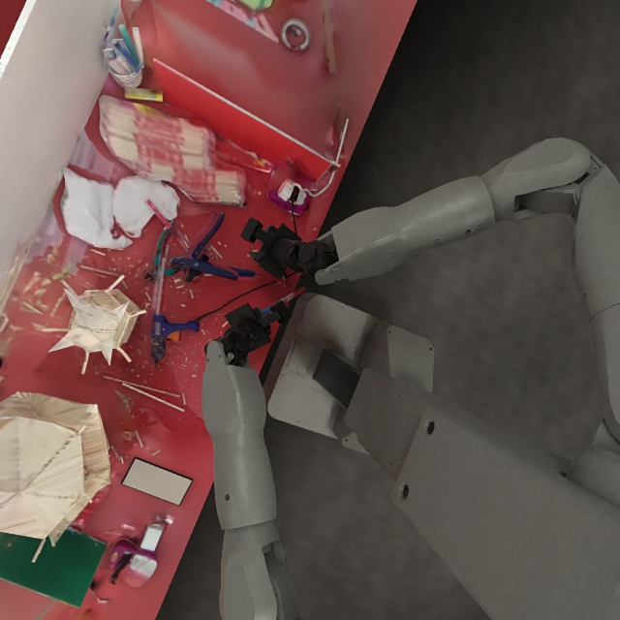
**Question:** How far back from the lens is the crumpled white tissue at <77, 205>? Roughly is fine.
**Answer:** 1.03 m

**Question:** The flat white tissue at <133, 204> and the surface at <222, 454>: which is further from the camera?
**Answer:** The flat white tissue at <133, 204>

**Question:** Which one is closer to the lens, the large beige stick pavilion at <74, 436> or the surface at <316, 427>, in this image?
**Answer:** The large beige stick pavilion at <74, 436>

